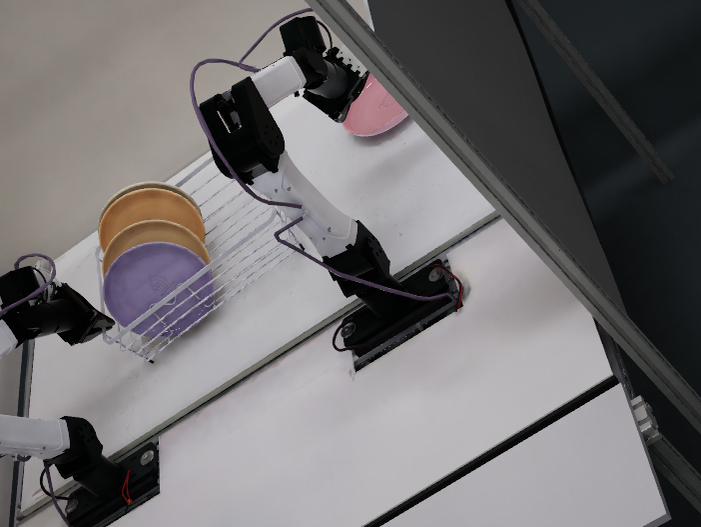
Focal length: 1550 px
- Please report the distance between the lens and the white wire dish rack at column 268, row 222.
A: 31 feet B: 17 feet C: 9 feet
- C
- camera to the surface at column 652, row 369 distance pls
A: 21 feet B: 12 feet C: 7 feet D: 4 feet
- C
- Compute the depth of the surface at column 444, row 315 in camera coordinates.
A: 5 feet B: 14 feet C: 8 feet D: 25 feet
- C
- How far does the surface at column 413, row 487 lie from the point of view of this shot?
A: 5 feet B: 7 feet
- B
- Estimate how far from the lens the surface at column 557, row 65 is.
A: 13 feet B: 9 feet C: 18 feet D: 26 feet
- A
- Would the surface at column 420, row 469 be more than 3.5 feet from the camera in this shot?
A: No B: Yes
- B
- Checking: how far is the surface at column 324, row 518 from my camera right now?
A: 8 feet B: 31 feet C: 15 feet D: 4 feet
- A
